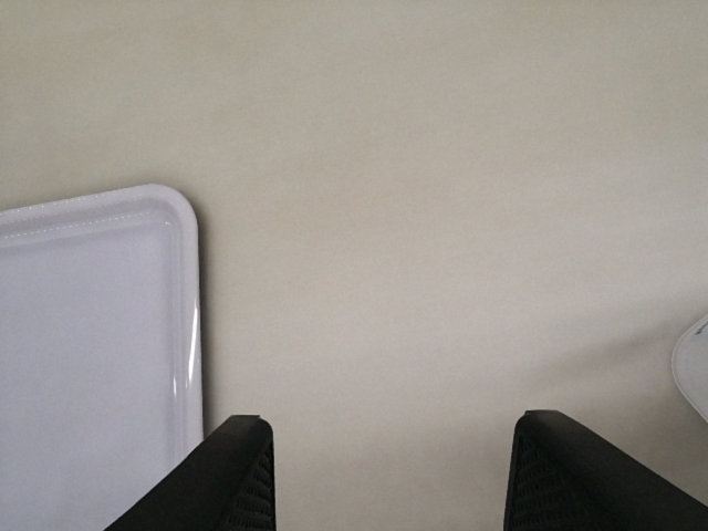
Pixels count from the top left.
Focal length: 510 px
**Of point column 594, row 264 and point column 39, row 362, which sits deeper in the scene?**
point column 39, row 362

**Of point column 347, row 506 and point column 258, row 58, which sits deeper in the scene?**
point column 258, row 58

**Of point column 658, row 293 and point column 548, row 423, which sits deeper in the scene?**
point column 658, row 293

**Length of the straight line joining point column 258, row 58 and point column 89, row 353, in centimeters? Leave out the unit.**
19.7

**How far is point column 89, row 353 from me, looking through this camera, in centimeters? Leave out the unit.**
29.2

